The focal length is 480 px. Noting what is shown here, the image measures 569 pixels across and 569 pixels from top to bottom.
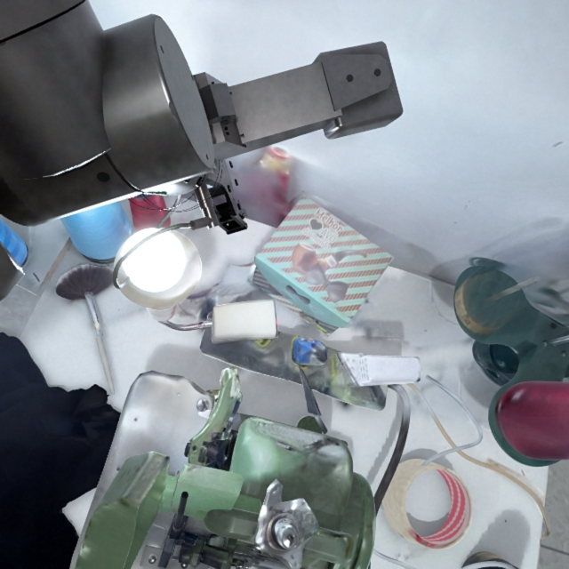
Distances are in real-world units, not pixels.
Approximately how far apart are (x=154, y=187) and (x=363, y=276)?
0.388 metres

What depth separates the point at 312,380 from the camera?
570 mm

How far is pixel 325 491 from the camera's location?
40.8cm

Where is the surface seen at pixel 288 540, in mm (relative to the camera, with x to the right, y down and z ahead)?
(3, 181, 338)

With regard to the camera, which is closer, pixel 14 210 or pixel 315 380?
pixel 14 210

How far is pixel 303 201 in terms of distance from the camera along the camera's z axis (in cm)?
56.7

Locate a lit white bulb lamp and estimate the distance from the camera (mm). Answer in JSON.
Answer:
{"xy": [161, 268], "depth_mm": 374}

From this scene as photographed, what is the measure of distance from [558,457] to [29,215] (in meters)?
0.494

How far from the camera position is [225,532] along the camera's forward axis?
14.10 inches

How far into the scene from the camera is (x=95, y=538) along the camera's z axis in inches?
12.31

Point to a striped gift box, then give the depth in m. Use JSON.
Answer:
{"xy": [343, 270], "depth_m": 0.549}

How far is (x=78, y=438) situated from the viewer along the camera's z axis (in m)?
0.545

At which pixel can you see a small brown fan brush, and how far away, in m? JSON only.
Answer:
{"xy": [92, 276], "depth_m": 0.604}

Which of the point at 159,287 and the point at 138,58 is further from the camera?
the point at 159,287

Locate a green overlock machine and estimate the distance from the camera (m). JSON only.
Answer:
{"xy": [176, 476], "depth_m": 0.345}

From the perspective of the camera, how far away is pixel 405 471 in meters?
0.563

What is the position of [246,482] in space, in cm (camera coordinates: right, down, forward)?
(-3.2, 16.5, 39.9)

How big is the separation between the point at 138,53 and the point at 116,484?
0.850 ft

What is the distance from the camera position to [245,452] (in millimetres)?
410

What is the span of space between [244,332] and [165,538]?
21.3 cm

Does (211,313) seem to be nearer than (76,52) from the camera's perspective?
No

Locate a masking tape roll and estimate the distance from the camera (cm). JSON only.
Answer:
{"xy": [452, 530], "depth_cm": 55.8}
